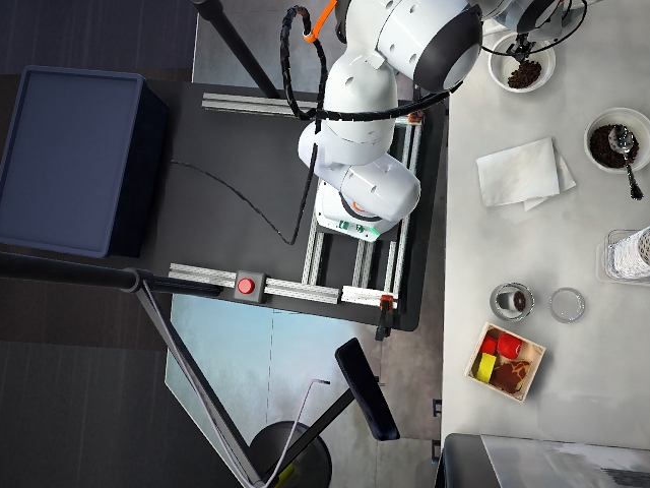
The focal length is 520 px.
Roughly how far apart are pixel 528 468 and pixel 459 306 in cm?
39.5

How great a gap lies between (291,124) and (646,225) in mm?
911

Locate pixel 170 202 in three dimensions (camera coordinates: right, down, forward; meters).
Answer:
(-0.432, -0.115, 1.472)

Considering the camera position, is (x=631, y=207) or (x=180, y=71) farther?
(x=180, y=71)

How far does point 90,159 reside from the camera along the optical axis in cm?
135.3

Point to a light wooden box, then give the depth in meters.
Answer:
(538,351), 1.129 meters

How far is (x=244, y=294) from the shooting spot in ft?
4.38

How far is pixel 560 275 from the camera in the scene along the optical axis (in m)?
1.20

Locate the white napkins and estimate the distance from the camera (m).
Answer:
[526, 167], 1.233 m

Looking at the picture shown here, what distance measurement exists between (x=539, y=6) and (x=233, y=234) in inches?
35.39

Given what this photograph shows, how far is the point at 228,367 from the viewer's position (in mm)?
2219

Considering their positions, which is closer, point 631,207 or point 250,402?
point 631,207

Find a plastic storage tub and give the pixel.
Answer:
(83,131)

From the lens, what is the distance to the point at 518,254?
1.23 meters

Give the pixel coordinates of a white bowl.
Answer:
[649, 141]

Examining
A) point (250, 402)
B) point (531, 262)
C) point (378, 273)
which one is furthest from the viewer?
point (250, 402)

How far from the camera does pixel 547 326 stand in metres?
1.19

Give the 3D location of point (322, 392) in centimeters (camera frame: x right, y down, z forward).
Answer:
(-1.0, 60.6, 212.5)

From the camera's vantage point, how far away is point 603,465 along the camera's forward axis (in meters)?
0.98

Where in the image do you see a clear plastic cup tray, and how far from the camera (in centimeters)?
(601,260), 113.8 centimeters

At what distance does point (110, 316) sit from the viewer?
2361 mm

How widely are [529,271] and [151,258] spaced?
99.2cm
